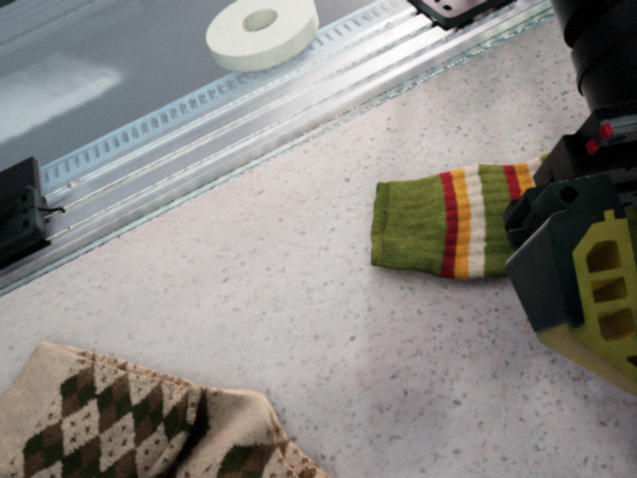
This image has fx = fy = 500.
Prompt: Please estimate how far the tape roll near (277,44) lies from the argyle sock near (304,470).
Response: It comes to 397 millimetres.

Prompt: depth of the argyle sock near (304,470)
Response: Approximately 279 millimetres.

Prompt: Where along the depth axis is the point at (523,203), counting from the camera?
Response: The camera is 202 millimetres from the point at (523,203).

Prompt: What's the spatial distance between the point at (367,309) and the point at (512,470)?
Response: Somewhere around 124 millimetres.

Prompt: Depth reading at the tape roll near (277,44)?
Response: I'd say 507 millimetres.

